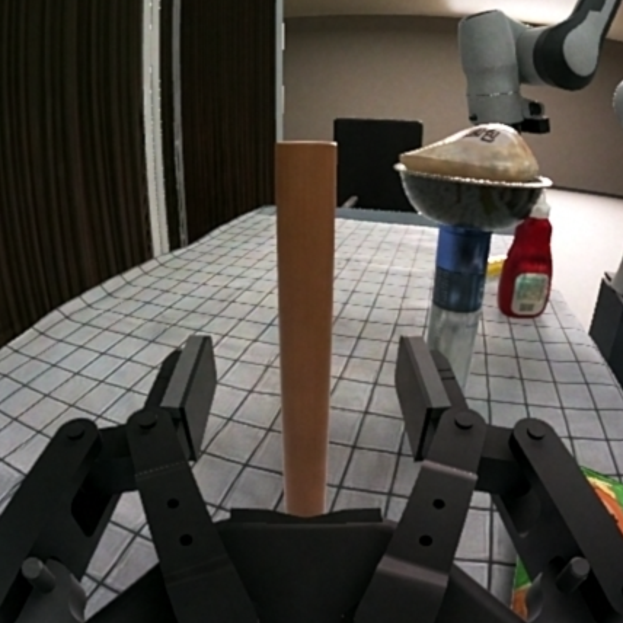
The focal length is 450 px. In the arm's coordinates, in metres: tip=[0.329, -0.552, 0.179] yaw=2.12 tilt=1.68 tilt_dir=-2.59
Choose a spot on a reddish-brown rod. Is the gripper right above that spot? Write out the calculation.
Reddish-brown rod: at (299, 421)
Where the gripper would land: (305, 608)
Gap right in the image ~ -0.003 m
Gap up in the image ~ 0.052 m
Image right, in the arm's axes = (cos(yaw), sin(yaw)) = (cos(2.12), sin(2.12)) = (-0.522, 0.853)
Image up, in the arm's axes = (-sin(yaw), cos(yaw)) = (-0.853, -0.522)
Move = gap right * image right + gap up * image up = -0.003 * (-0.522, 0.853) + 0.052 * (-0.853, -0.522) = (-0.043, -0.030) m
Goal = tip + move = (0.329, -0.552) + (-0.043, -0.030) = (0.286, -0.582) m
Distance to move = sqrt((-0.043)**2 + (-0.030)**2) = 0.052 m
Lined up (within 0.02 m)? 0.052 >= 0.02, so no
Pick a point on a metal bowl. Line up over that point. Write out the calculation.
Metal bowl: at (485, 207)
Where the gripper would land: (305, 608)
Gap right in the image ~ 0.128 m
Gap up in the image ~ 0.171 m
Image right, in the arm's axes = (cos(yaw), sin(yaw)) = (cos(2.12), sin(2.12)) = (-0.522, 0.853)
Image up, in the arm's axes = (-sin(yaw), cos(yaw)) = (-0.853, -0.522)
Move = gap right * image right + gap up * image up = 0.128 * (-0.522, 0.853) + 0.171 * (-0.853, -0.522) = (-0.213, 0.020) m
Goal = tip + move = (0.329, -0.552) + (-0.213, 0.020) = (0.116, -0.532) m
Distance to move = sqrt((-0.213)**2 + 0.020**2) = 0.214 m
Lined up already (within 0.02 m)? 0.214 >= 0.02, so no
